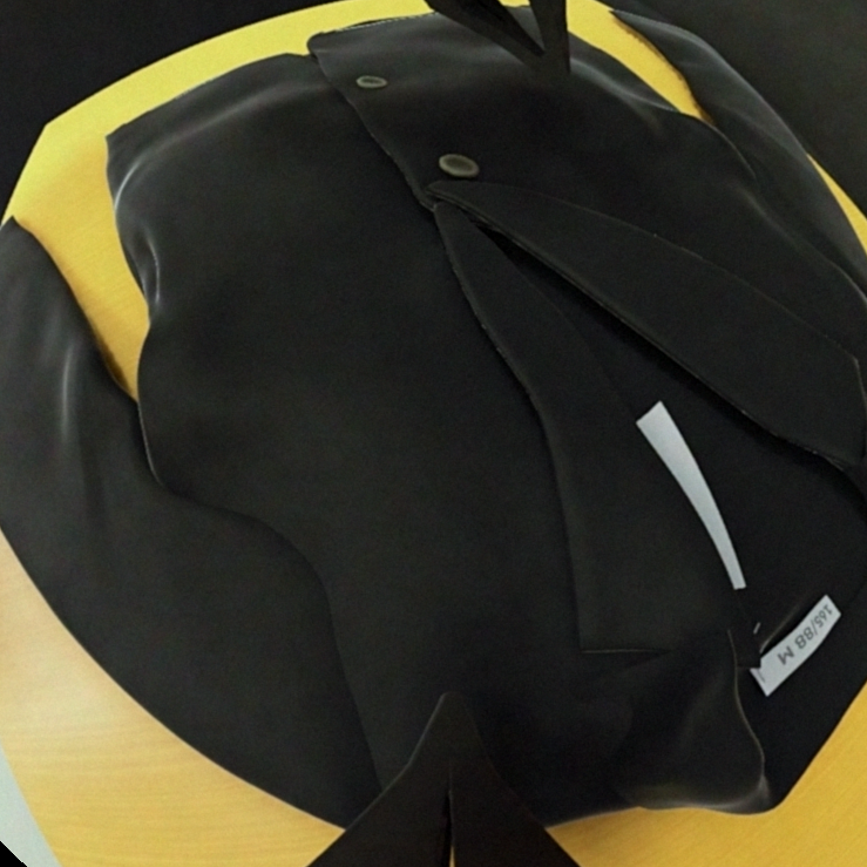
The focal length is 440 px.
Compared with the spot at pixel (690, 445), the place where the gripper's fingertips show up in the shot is lower.
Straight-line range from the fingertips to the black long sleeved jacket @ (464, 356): 5.1in.
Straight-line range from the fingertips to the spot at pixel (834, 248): 13.0in.
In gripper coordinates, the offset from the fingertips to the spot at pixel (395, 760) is 0.8in left, 2.0in down and 0.5in forward.
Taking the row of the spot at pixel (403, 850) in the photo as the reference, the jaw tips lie above it.
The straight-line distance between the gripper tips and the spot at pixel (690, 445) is 5.8in.
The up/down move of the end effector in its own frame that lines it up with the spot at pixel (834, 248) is 6.1in up.
